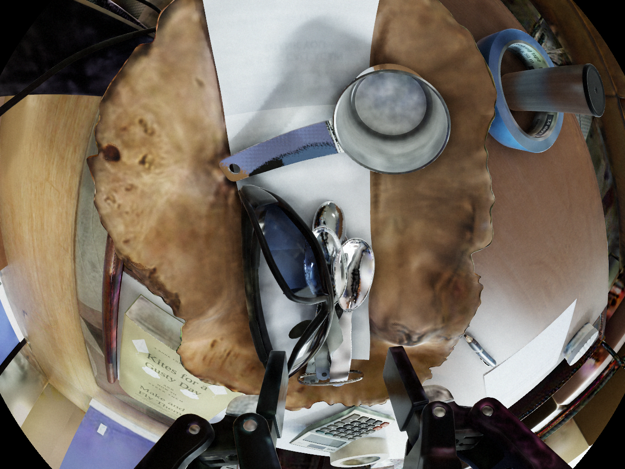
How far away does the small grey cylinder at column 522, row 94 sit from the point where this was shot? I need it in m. Approximately 0.101 meters.
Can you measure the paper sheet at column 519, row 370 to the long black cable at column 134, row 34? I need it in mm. Straight line: 763 millimeters.
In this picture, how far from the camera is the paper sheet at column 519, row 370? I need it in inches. About 11.1 inches from the camera.
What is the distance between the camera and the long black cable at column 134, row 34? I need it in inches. Looks like 5.8 inches.
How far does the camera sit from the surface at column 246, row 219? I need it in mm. Roughly 136 millimeters from the viewpoint.
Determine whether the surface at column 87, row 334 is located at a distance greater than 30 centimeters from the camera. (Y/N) Y
